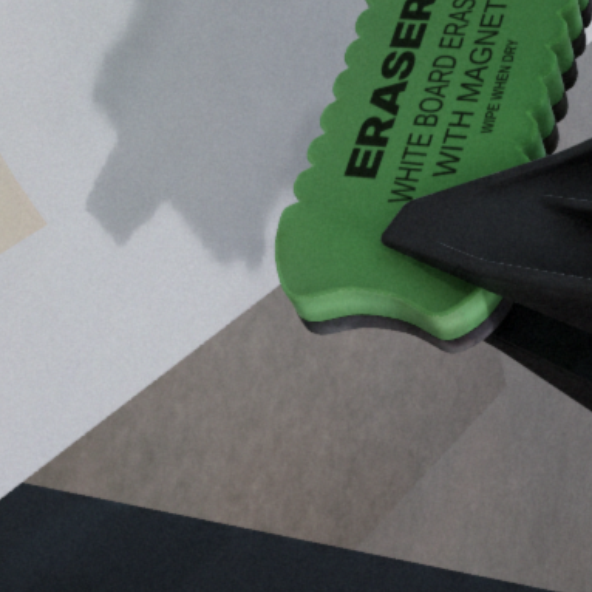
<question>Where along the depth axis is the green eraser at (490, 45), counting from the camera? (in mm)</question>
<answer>Approximately 344 millimetres</answer>
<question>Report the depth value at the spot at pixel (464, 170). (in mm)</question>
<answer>Approximately 326 millimetres</answer>
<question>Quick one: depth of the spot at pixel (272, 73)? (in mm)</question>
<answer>Approximately 420 millimetres</answer>
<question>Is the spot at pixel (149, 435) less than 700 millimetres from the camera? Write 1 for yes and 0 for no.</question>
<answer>0</answer>
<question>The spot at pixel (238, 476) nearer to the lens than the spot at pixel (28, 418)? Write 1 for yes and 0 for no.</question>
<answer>0</answer>
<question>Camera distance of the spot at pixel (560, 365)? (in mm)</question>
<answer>Approximately 316 millimetres</answer>
